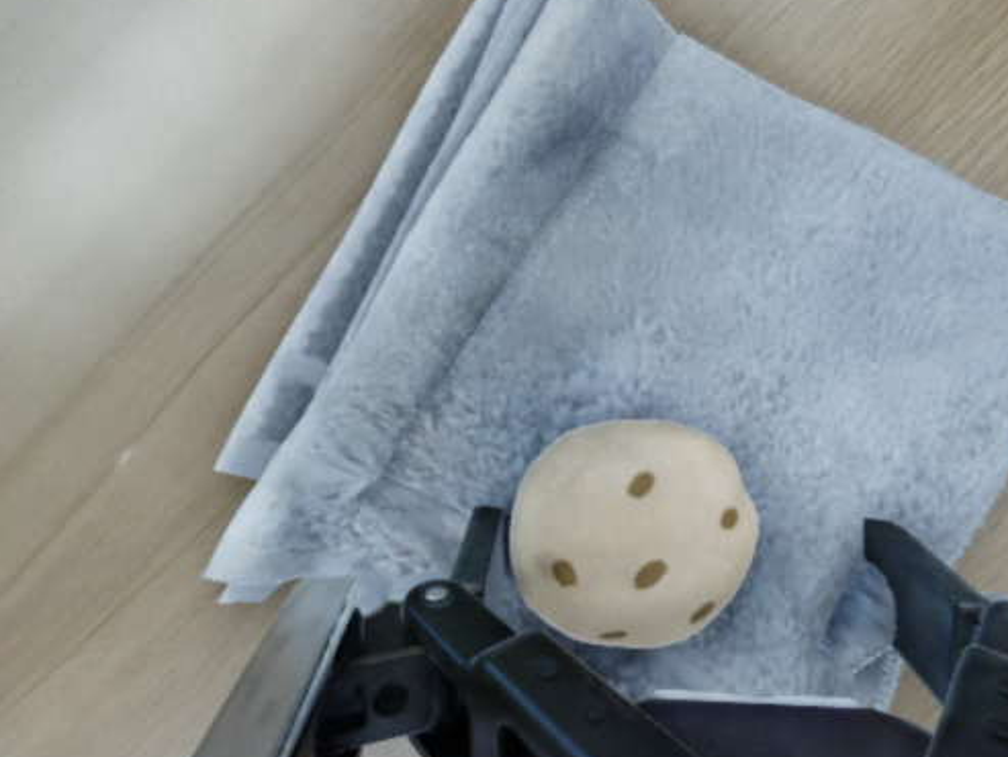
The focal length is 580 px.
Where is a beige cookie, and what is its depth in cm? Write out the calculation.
Position in the image: (602, 500)
Edge pixels: (509, 533), (758, 533)
Size in pixels = 758 - 509 = 249 px
Real size ≈ 5.0 cm
Distance = focal length · real size / size in pixels = 580 · 5.0 / 249 = 11.6 cm
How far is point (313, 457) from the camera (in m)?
0.133
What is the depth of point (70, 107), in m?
0.170
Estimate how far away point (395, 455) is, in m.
0.141
